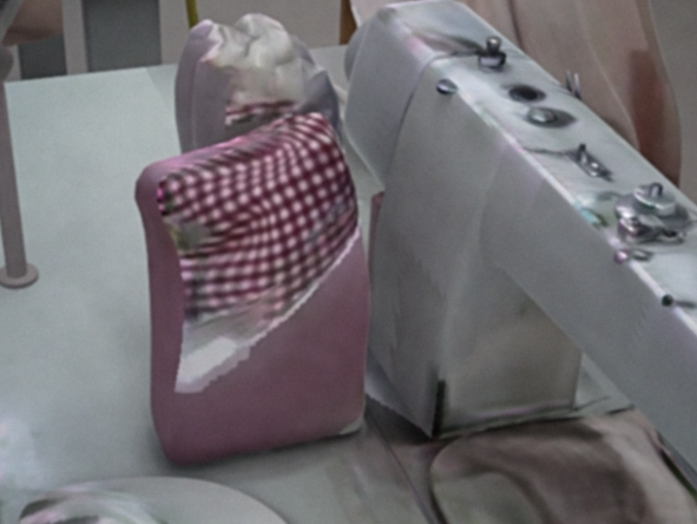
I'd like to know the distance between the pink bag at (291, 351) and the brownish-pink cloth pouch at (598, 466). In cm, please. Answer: 19.8
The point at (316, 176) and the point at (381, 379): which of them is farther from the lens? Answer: point at (381, 379)
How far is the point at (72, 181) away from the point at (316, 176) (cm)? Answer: 43.4
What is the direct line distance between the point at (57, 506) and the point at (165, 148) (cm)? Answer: 50.2
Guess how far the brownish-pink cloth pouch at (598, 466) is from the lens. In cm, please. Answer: 73.9
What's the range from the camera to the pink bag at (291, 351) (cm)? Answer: 73.2
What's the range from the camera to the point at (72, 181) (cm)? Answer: 106.1
